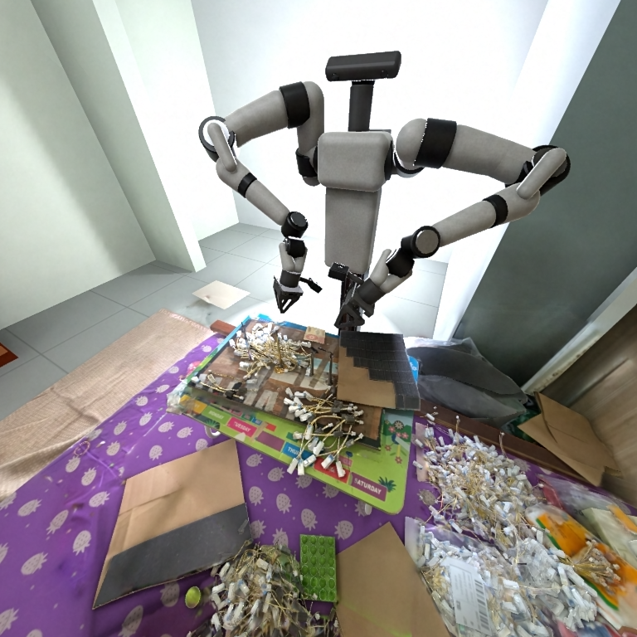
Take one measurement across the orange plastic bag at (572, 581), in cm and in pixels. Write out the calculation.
Physical size ≈ 20.3 cm
Edge pixels: (546, 614), (604, 543)
Size in pixels = sqrt((604 - 546)^2 + (614 - 543)^2) = 92 px
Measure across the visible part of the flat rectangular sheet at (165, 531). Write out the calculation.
Physical size ≈ 28.5 cm
Edge pixels: (144, 471), (182, 578)
Size in pixels = sqrt((182 - 144)^2 + (578 - 471)^2) = 114 px
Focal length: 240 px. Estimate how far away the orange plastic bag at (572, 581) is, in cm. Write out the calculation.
Distance from the camera = focal length * physical size / size in pixels = 240 * 20.3 / 92 = 53.0 cm
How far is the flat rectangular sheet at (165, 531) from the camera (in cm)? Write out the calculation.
Distance from the camera = focal length * physical size / size in pixels = 240 * 28.5 / 114 = 60.0 cm
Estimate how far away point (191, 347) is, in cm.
169.3
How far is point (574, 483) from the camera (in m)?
0.69
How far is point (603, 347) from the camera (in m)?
0.95
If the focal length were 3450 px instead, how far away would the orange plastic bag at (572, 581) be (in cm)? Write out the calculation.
Distance from the camera = focal length * physical size / size in pixels = 3450 * 20.3 / 92 = 761.2 cm
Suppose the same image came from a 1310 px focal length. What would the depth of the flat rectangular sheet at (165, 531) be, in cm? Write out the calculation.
Distance from the camera = focal length * physical size / size in pixels = 1310 * 28.5 / 114 = 327.5 cm
